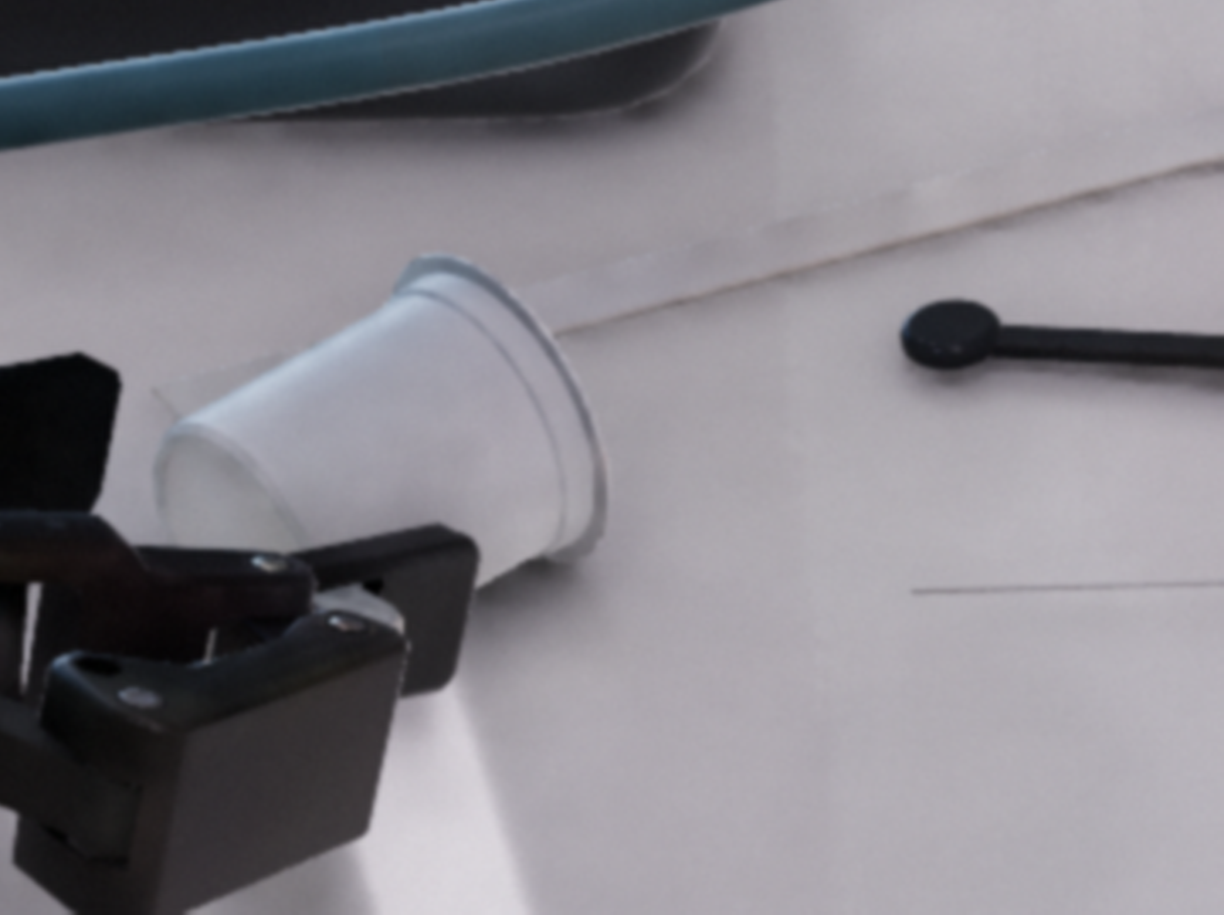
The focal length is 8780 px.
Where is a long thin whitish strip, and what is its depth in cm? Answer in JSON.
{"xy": [622, 289], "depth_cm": 122.3}
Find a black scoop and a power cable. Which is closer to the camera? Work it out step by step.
Black scoop: pixel (927, 333), depth ≈ 120.3 cm
Power cable: pixel (161, 79), depth ≈ 105.4 cm
Depths: 105.4 < 120.3
Answer: power cable
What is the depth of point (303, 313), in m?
1.229
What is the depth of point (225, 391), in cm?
121.2
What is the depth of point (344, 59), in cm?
104.4
